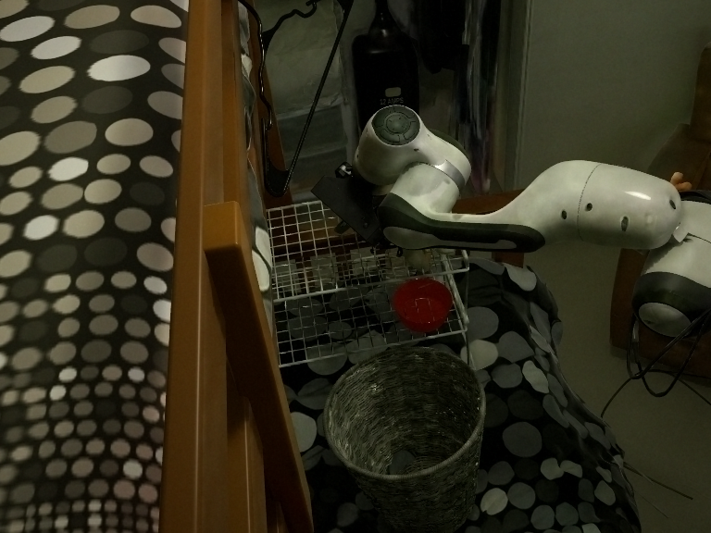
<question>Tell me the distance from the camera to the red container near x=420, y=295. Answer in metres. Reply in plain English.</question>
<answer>1.64 metres or so.</answer>
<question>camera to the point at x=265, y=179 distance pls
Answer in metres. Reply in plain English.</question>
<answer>That's 1.12 metres.</answer>
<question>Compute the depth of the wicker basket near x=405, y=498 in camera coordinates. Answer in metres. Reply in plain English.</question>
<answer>1.28 metres from the camera.</answer>
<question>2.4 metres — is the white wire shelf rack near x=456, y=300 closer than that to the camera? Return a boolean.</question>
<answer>true</answer>
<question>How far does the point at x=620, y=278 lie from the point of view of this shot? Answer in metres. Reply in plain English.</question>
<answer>About 2.36 metres.</answer>
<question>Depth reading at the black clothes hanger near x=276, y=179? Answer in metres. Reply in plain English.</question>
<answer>The black clothes hanger near x=276, y=179 sits about 1.13 metres away.</answer>
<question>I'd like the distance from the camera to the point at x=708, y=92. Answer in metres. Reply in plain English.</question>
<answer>Approximately 2.35 metres.</answer>
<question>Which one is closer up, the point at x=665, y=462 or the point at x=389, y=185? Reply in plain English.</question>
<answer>That's the point at x=389, y=185.</answer>
